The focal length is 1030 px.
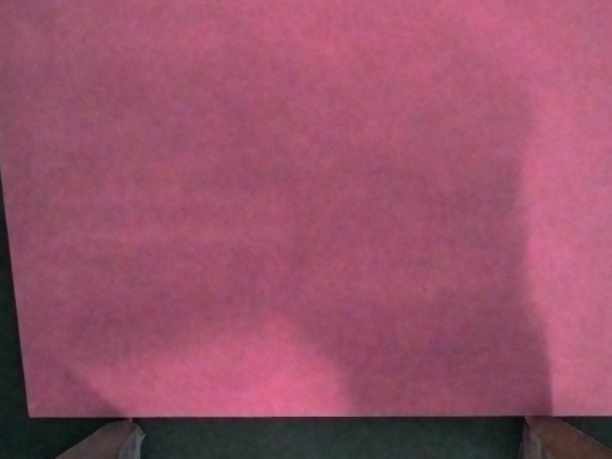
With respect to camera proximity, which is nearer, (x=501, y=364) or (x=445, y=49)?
(x=445, y=49)

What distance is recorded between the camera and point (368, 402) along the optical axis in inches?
6.68

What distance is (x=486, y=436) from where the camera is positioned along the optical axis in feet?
0.580

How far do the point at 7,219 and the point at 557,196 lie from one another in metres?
0.083

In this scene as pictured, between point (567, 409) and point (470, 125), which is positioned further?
point (567, 409)

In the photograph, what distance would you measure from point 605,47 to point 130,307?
8.2 centimetres

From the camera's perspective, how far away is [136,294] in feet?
0.528

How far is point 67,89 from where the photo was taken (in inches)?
5.79

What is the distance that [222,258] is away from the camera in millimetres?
158

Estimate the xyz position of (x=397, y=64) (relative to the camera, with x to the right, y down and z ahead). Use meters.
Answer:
(0.013, -0.024, 0.146)

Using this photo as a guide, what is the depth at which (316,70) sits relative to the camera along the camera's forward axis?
0.480 ft

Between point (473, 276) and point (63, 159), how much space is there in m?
0.065

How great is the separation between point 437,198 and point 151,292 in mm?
47

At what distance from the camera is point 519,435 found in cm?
17.7

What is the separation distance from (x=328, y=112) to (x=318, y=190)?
0.012m

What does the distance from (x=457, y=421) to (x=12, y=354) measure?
0.247 feet

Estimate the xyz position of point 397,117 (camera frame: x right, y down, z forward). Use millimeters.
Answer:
(13, -16, 149)

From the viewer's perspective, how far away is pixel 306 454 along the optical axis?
178mm

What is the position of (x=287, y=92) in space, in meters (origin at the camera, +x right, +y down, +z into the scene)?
(-0.003, -0.020, 0.148)

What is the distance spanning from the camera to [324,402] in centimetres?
17.0
